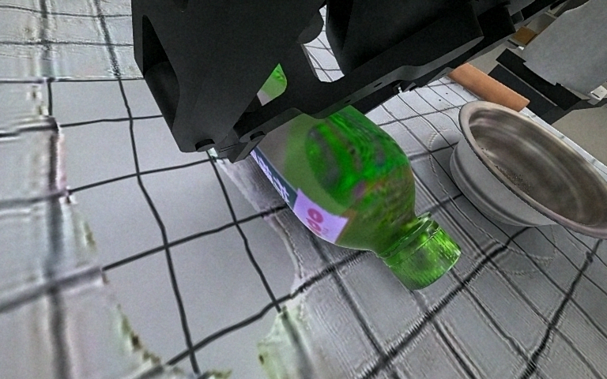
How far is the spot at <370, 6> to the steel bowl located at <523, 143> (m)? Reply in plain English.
Somewhere around 0.264 m.

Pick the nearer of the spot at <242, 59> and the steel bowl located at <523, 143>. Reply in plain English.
Closer: the spot at <242, 59>

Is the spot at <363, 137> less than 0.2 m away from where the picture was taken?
yes

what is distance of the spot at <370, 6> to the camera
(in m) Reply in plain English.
Maybe 0.039 m.

